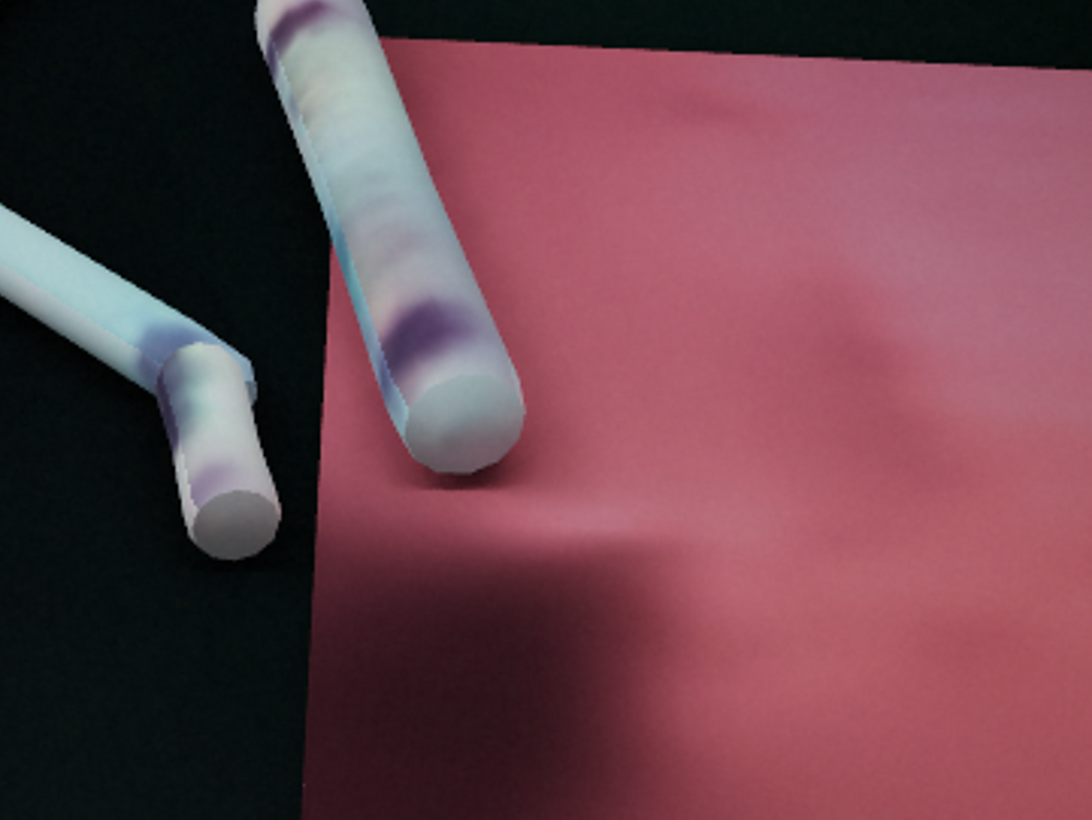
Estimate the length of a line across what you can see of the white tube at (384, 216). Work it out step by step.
True span ≈ 2.9 cm
Endpoints: (333, 238), (438, 195)
Span in the image = √((438 − 333)² + (238 − 195)²) = 113 px
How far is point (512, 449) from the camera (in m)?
0.782
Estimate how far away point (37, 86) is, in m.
0.924
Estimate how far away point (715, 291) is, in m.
0.843
